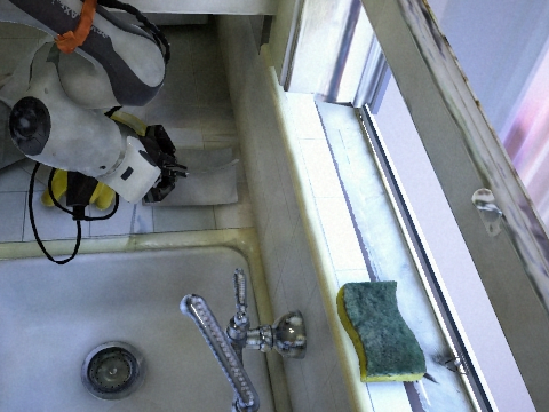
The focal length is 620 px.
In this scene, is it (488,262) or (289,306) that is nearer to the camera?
(488,262)

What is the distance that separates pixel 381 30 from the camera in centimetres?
69.9

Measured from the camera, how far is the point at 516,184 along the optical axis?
19.75 inches

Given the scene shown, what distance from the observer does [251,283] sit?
3.515 ft

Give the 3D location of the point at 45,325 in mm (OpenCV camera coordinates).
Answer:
(-422, 220, 1143)

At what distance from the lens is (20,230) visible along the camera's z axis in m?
1.05

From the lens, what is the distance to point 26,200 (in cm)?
109.0

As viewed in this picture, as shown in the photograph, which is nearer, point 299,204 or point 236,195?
point 299,204

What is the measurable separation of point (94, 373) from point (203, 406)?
0.21 m

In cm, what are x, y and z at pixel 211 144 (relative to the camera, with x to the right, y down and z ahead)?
(-12.7, -12.2, 123.7)

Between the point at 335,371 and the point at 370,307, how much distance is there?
3.42 inches

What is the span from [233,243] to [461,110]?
0.62 metres

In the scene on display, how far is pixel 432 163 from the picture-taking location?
1.951 ft

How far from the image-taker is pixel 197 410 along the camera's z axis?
3.546 ft

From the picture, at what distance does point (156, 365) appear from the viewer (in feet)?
3.70

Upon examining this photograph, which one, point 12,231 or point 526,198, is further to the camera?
point 12,231

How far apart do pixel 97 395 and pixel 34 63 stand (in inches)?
22.89
